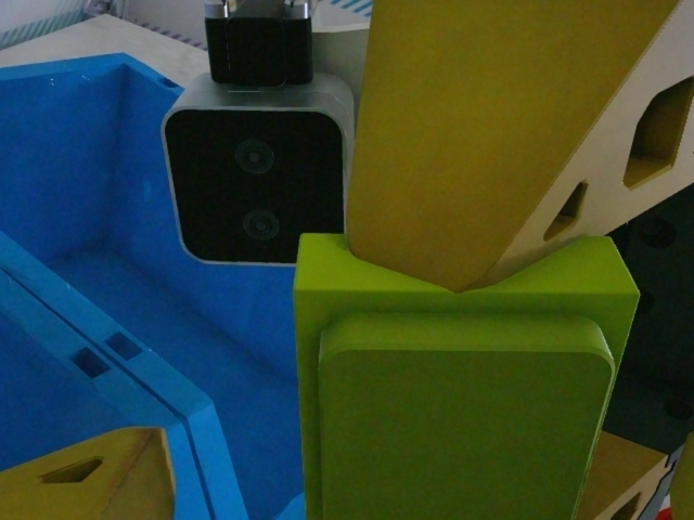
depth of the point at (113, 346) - 0.208 meters
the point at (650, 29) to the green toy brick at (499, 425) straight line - 0.039 meters
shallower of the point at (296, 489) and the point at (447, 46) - the point at (447, 46)
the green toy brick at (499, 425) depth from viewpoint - 0.068 meters
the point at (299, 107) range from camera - 0.154 meters
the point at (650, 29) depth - 0.064 meters
